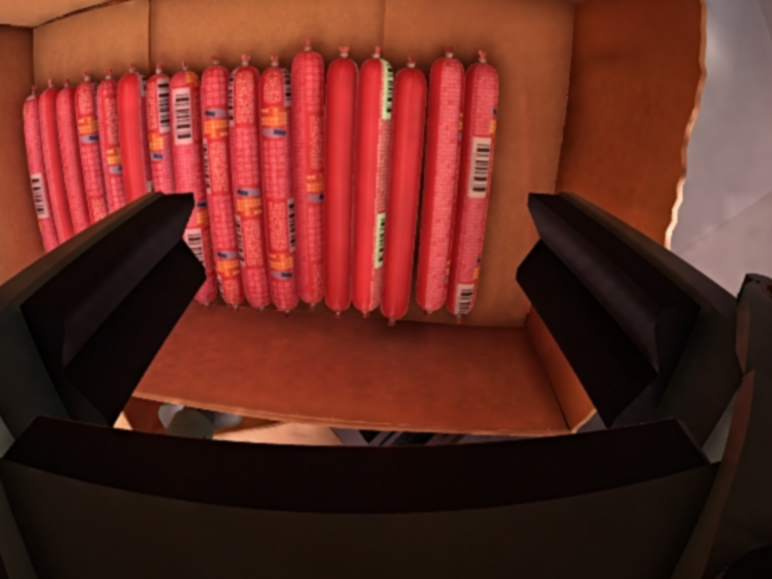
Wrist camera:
Prompt: distance left right from fingers to point column 486, row 128? Give it in centimeters. Roughly is fine. Use signs: + is right.
Response: 6

Prompt: What's the distance from the claw tips to the red sausage at column 416, row 90? Give it in centimeters. Roughly is fine.
Response: 12

Prompt: By how much should the gripper move forward to bring its tips level with point column 370, row 7? Give it in centimeters. Roughly is fine.
Response: 13

Prompt: Quick check: fingertips to point column 486, row 128, along the approach axis, how far? Give it in centimeters. Roughly is fine.
Response: 11

